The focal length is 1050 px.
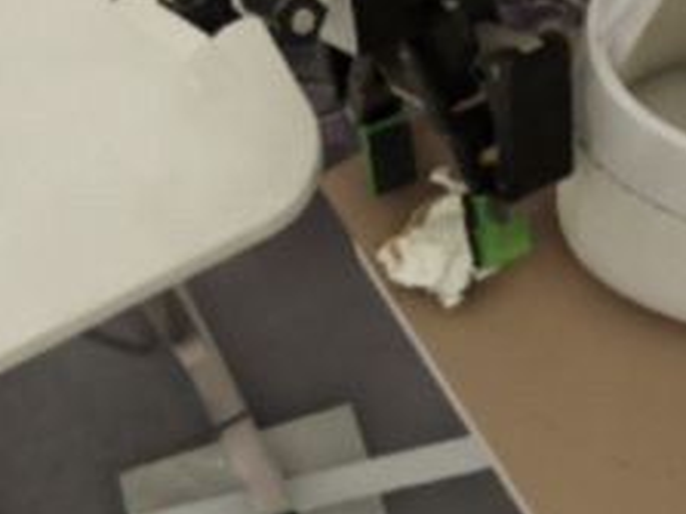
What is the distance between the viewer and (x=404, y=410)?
4.605ft

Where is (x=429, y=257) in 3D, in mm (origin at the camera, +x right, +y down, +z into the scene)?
(38, 1, 484)

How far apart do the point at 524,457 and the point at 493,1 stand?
0.637 ft

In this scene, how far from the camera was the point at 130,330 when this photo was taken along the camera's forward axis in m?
1.489

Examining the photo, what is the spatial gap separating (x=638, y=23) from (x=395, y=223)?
15.7cm

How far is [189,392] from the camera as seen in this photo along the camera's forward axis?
1.442 metres

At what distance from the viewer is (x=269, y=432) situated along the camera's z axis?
55.42 inches

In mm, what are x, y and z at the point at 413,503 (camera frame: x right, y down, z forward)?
(90, 317, 1352)

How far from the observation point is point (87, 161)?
0.556 metres

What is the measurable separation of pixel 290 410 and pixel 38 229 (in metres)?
0.908

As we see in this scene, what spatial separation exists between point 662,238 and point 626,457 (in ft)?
0.329

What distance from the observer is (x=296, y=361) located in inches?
56.93

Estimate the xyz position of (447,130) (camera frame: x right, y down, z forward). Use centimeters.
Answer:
(3.9, -4.8, 41.8)

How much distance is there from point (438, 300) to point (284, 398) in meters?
0.948

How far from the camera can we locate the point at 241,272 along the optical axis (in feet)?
4.953

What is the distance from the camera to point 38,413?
4.757 feet

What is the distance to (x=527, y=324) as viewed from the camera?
49.3 centimetres
